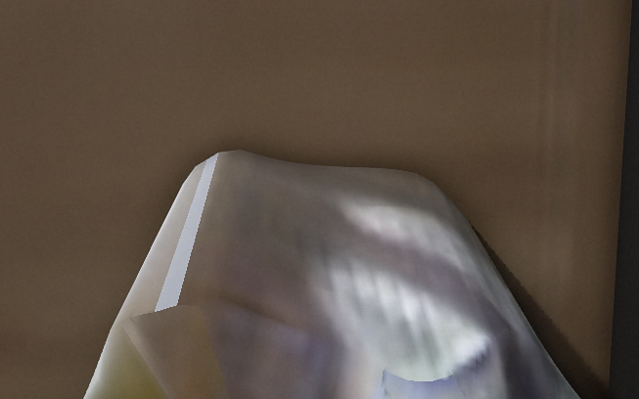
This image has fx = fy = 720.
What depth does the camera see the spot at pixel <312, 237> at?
~85 mm
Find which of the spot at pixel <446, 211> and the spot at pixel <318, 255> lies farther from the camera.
The spot at pixel <446, 211>
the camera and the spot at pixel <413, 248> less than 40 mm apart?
No
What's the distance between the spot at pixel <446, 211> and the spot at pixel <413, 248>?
~18 mm
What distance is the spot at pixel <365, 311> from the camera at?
~71 mm
